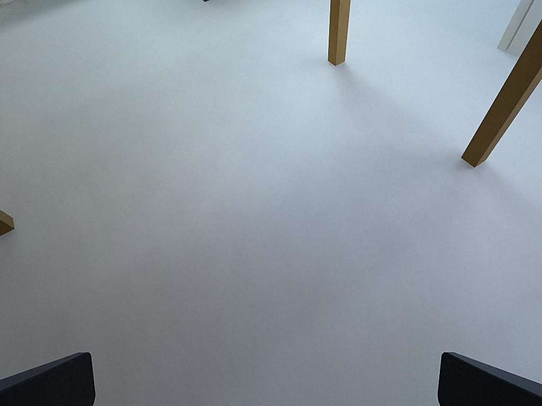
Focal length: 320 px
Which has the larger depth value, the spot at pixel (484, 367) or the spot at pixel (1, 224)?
spot at pixel (1, 224)
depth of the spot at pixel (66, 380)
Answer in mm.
72
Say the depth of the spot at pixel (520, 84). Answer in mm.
887
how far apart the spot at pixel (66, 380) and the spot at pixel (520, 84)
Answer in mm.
1153
